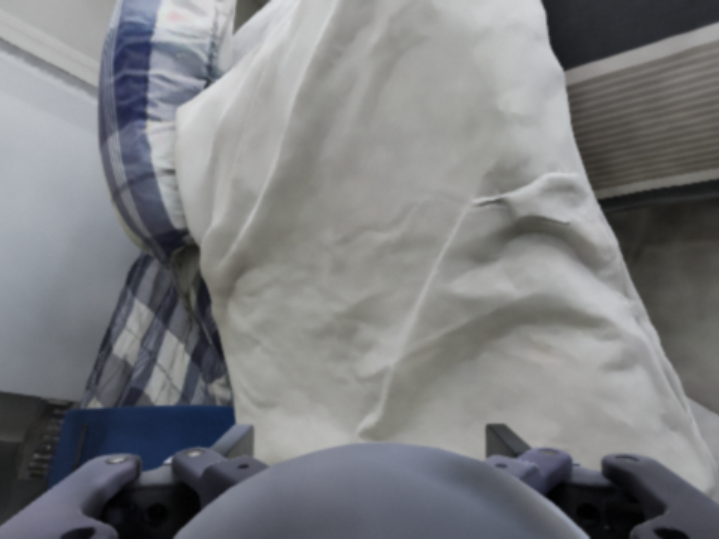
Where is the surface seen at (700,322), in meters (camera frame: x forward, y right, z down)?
(0.396, 0.275, 0.043)

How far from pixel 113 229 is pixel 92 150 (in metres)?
0.24

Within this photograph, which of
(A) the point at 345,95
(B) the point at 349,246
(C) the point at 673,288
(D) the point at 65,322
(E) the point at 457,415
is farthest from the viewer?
(D) the point at 65,322

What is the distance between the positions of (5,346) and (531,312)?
159.4 centimetres

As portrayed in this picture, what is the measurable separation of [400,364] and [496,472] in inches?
11.26

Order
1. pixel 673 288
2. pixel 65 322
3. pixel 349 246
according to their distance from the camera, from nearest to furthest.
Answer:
pixel 349 246 < pixel 673 288 < pixel 65 322

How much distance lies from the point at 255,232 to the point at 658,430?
35.8cm

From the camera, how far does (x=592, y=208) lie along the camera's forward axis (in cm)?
30.1

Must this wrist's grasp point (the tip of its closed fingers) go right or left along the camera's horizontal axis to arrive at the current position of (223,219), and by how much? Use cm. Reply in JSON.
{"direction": "left", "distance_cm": 14.8}

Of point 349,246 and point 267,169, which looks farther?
point 267,169

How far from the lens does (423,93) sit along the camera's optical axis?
1.060ft

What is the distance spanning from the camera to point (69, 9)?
128.9cm

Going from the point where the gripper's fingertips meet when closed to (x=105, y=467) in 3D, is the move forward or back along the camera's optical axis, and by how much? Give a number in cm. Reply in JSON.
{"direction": "back", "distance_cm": 6.8}

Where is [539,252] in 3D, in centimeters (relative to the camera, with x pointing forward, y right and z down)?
(30.6, 11.3, -1.1)

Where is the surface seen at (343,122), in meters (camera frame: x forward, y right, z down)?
(0.369, -0.012, -0.111)

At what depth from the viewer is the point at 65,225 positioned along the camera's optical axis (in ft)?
4.72

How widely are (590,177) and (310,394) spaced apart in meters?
0.30

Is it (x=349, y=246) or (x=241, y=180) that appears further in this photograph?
(x=241, y=180)

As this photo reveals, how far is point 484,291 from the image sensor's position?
31.5cm

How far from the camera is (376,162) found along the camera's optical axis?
35.5 centimetres

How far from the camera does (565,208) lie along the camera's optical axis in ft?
0.97

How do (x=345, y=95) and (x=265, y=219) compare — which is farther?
(x=265, y=219)

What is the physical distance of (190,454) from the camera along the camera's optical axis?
0.14 meters

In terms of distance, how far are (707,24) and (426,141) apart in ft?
0.58

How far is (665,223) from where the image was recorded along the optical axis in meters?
0.44

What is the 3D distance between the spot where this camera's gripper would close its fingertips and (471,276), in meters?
0.16

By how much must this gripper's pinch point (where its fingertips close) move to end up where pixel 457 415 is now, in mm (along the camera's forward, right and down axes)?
(146, 64, 33)
